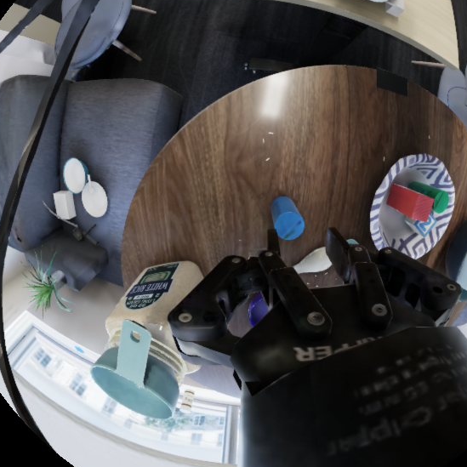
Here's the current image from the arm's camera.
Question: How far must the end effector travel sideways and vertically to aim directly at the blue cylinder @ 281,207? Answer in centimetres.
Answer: Needs 1.1 centimetres to the left and 0.9 centimetres up to point at the blue cylinder @ 281,207.

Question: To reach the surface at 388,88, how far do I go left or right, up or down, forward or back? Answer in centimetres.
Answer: You'd move 13.2 centimetres to the right, 15.7 centimetres up and 9.9 centimetres forward.

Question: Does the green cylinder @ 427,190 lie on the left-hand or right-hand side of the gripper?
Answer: Looks like right.

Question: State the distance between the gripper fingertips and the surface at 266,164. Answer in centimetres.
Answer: About 11.5 centimetres.

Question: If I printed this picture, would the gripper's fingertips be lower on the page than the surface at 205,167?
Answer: Yes.

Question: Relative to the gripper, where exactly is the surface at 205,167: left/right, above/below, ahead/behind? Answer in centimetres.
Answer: Approximately 9.7 centimetres to the left, 4.7 centimetres up and 10.0 centimetres forward.

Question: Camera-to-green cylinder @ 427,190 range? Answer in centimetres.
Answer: Roughly 21.7 centimetres.

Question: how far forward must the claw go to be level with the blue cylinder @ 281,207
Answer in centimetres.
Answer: 5.8 centimetres forward.

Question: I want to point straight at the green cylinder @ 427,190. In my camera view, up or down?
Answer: Go up.

